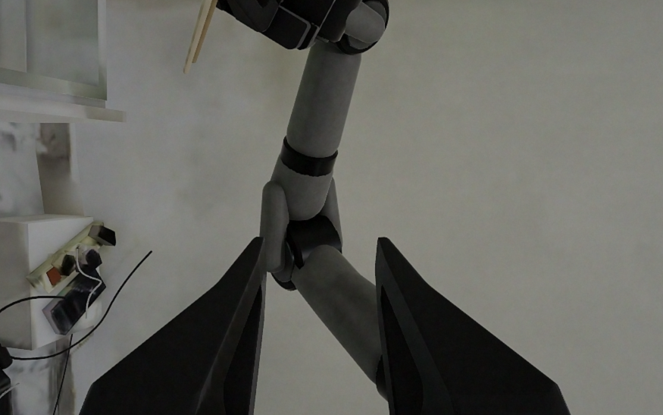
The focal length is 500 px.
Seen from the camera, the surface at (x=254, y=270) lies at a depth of 0.13 m.
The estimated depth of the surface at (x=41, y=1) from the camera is 0.72 m.
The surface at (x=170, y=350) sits 0.09 m from the camera.
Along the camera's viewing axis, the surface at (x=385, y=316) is 0.14 m out.
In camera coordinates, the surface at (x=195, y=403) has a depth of 0.08 m.
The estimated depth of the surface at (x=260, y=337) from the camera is 0.15 m.
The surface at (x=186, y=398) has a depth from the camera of 0.08 m.
